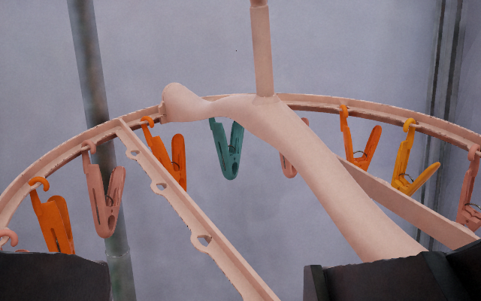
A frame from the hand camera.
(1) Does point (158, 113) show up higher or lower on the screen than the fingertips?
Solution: Higher
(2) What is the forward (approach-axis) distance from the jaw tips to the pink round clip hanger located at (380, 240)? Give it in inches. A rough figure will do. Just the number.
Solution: 3
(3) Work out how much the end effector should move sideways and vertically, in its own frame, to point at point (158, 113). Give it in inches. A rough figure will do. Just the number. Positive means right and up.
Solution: -3, -4
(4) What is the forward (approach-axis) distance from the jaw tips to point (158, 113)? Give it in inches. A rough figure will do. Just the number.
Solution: 13
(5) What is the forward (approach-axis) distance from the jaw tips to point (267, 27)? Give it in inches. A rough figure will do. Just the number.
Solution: 7
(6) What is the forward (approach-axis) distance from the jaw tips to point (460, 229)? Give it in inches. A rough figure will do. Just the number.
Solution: 5
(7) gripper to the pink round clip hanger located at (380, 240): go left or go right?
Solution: right
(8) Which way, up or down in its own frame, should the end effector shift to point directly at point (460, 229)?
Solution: down
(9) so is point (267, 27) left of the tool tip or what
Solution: Nope
